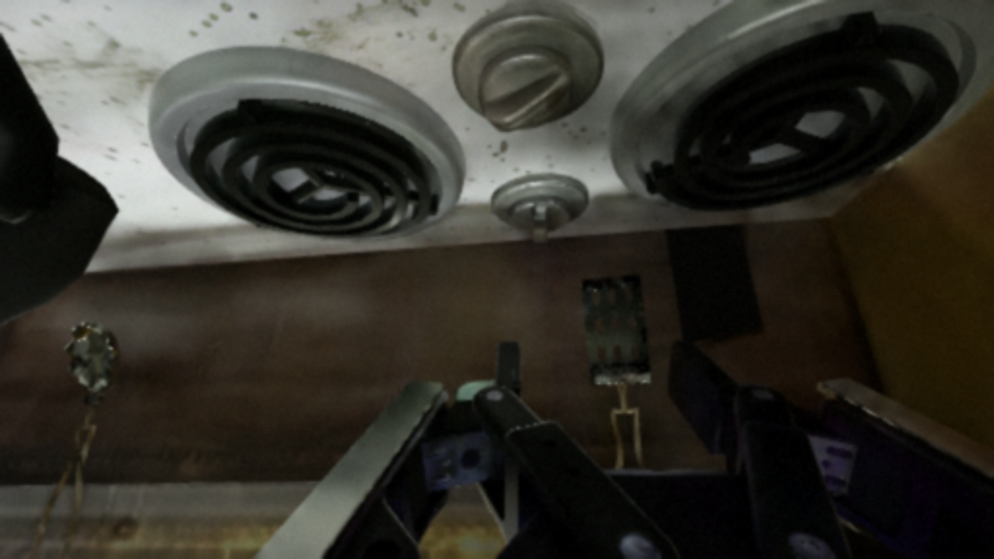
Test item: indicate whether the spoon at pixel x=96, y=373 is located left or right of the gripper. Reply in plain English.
It's left for the spoon.

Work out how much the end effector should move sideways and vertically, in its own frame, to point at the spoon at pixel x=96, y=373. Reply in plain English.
To center the spoon at pixel x=96, y=373 on the tool axis, the gripper moves 26.7 cm left and 4.7 cm down.

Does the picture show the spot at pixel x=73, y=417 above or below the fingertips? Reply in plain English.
In the picture, the spot at pixel x=73, y=417 is below the fingertips.

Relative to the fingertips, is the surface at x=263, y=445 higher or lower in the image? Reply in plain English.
In the image, the surface at x=263, y=445 appears lower than the fingertips.

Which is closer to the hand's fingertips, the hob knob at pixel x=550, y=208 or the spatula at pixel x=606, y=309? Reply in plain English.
The spatula is closer.

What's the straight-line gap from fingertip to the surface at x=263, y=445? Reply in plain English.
Roughly 22.4 cm.

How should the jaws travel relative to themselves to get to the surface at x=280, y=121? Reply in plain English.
Head 11.4 cm left, 8.6 cm up and 1.5 cm forward.

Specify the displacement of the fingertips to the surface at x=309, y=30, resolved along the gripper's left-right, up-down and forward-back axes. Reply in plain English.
Shift 9.7 cm left, 11.3 cm up and 0.6 cm forward.

